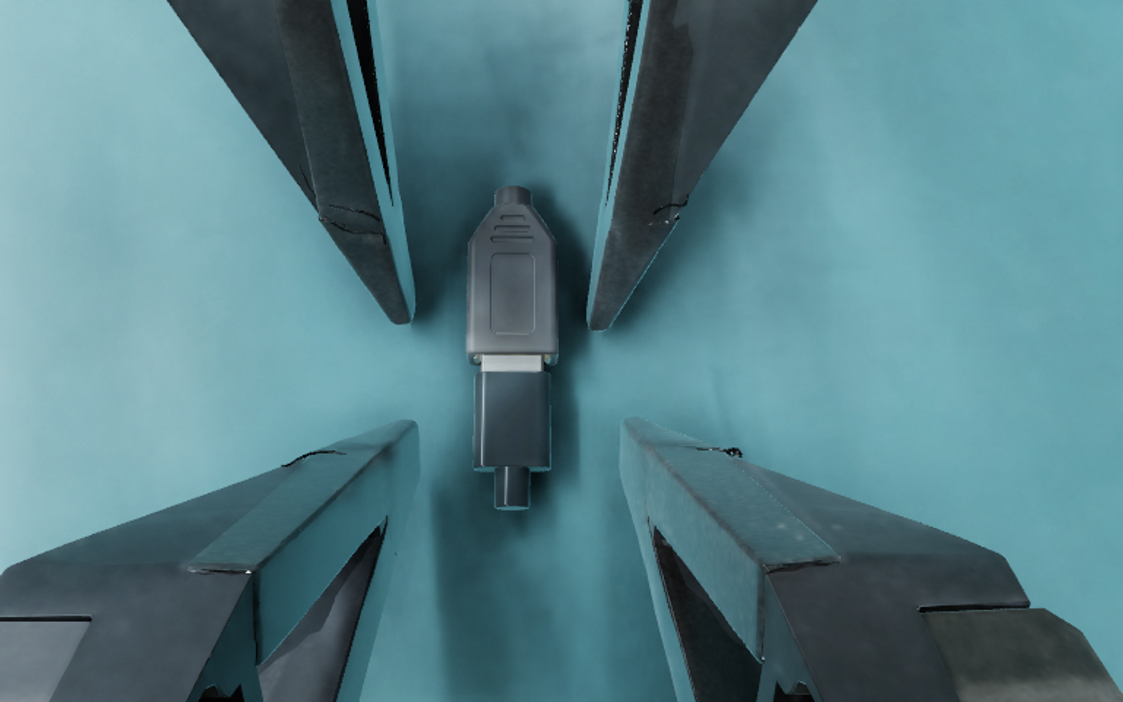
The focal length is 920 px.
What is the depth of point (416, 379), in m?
0.180
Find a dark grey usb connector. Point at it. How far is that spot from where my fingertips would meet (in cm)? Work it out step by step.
Where the fingertips would meet: at (518, 443), depth ≈ 16.3 cm
Dark grey usb connector: at (505, 318), depth ≈ 17.4 cm
Forward = object depth − fingertip depth = 17.4 − 16.3 = 1.1 cm
Right of the fingertips ≈ -0.3 cm
Down from the fingertips ≈ -2.2 cm
Total distance = √(forward² + right² + down²) = √(1.1² + (-0.3)² + (-2.2)²) = 2.5 cm
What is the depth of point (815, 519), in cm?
10.4
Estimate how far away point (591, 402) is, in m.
0.180
